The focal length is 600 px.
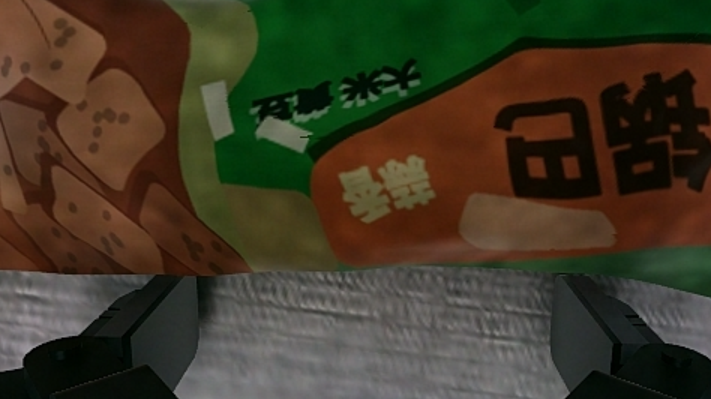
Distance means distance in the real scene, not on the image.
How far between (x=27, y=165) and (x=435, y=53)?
2.98 inches

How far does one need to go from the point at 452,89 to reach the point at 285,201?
0.107 feet

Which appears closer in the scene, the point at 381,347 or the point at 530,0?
the point at 530,0

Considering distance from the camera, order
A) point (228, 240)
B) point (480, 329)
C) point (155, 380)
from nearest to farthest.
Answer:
point (155, 380), point (228, 240), point (480, 329)

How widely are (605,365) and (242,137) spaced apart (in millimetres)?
77

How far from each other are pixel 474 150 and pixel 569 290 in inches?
2.27

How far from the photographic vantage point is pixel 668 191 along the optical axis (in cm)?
9.1

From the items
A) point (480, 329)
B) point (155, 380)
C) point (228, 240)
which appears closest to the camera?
point (155, 380)

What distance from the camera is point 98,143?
103 millimetres

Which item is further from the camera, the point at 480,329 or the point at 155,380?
the point at 480,329

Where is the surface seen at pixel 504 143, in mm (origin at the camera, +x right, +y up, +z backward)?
(23, 9, -90)

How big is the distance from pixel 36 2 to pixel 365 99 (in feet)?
0.18

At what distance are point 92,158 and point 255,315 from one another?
6.3cm

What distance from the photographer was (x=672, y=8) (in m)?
0.09

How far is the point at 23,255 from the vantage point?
130 mm

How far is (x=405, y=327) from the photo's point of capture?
5.99 inches

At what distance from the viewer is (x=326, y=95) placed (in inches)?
3.87

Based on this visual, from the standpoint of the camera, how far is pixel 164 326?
0.415ft

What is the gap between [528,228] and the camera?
9.9 centimetres

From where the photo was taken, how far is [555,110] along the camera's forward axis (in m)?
0.09

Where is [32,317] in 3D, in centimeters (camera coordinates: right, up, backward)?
(-8.0, -2.9, -15.6)

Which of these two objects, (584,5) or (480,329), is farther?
(480,329)

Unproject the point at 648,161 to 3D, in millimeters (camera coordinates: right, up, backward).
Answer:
(43, 6, -86)
